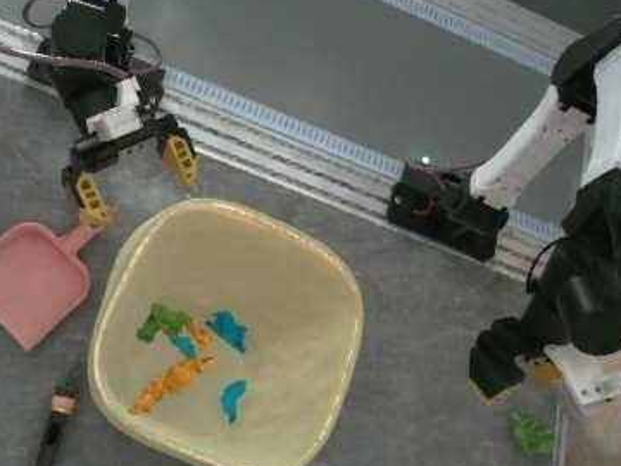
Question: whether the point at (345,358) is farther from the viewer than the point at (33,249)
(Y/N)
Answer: N

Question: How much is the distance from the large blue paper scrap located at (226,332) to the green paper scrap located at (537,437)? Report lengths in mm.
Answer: 508 mm

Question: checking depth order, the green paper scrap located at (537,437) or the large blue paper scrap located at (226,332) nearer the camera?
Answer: the large blue paper scrap

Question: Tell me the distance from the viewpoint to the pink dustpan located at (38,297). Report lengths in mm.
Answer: 893 mm

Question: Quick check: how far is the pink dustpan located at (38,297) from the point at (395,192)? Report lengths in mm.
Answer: 581 mm

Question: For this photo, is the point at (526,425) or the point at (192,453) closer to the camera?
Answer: the point at (192,453)

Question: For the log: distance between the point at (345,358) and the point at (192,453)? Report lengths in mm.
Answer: 183 mm

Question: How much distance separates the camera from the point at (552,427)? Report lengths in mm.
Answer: 1095 mm

